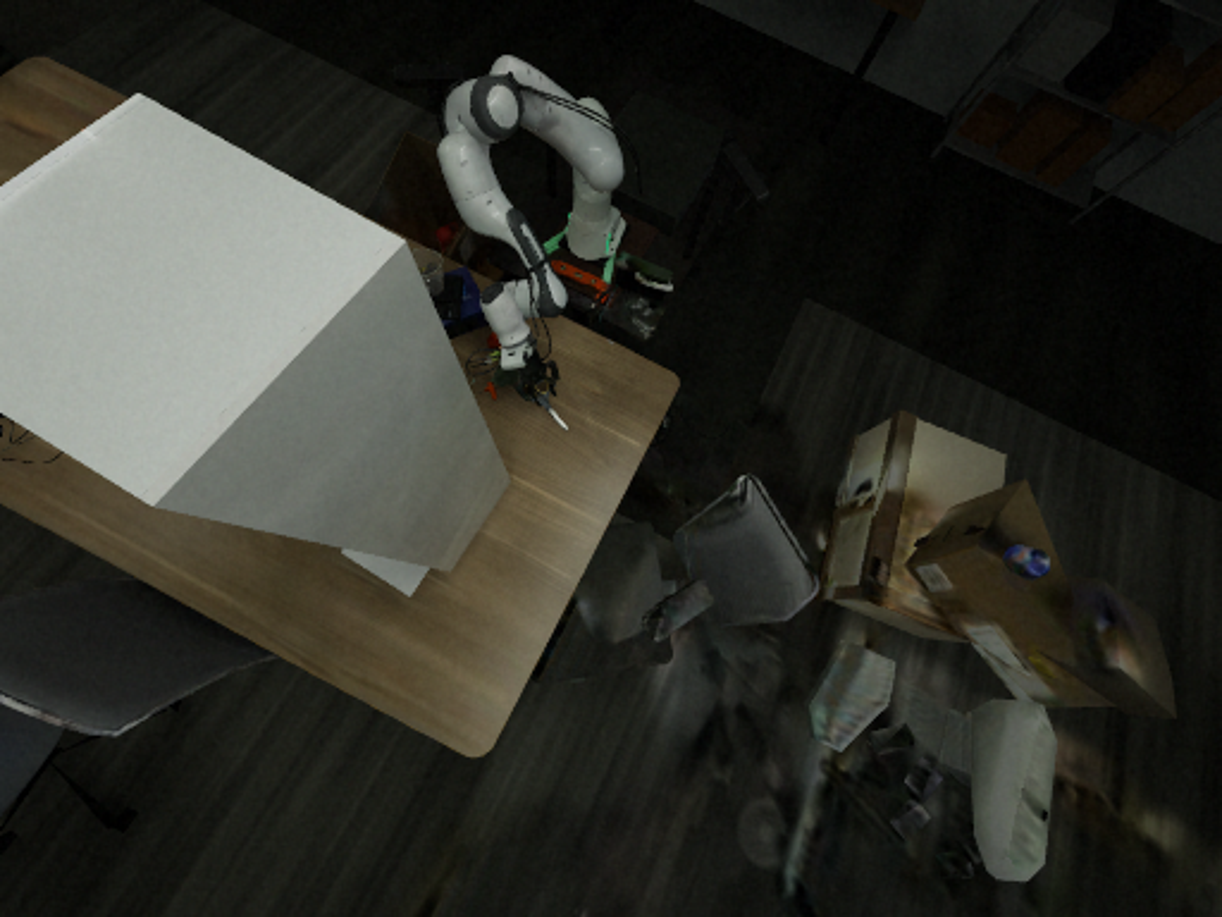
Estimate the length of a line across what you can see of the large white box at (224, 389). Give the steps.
True size ≈ 30.4 cm
Endpoints: (159, 508), (331, 198)
Size in pixels = √((331 - 159)² + (508 - 198)²) = 355 px
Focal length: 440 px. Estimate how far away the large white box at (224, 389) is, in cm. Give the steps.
Distance from the camera = focal length × true size / size in pixels = 440 × 30.4 / 355 = 37.7 cm
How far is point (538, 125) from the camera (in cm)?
101.2
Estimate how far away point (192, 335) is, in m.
0.36
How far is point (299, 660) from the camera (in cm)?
108.8
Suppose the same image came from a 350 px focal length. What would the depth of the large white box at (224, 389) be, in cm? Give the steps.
Distance from the camera = focal length × true size / size in pixels = 350 × 30.4 / 355 = 30.0 cm
